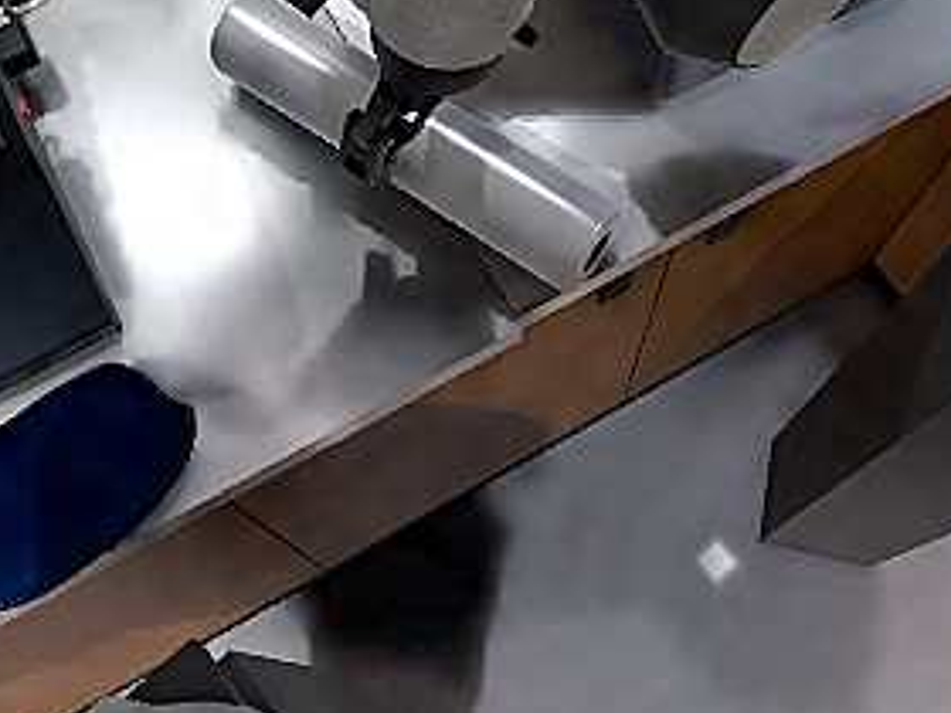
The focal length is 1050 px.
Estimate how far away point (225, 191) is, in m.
0.737
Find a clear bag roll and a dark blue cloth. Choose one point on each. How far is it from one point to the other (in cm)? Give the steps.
Clear bag roll: at (473, 137), depth: about 66.7 cm
Dark blue cloth: at (100, 466), depth: about 63.7 cm
Offset across the image: about 30.6 cm
Depth offset = 66.7 - 63.7 = 3.0 cm
Straight-line distance = sqrt(offset across the image^2 + depth offset^2) = sqrt(30.6^2 + 3.0^2) = 30.7 cm
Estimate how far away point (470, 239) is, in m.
0.710
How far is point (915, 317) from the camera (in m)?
0.890
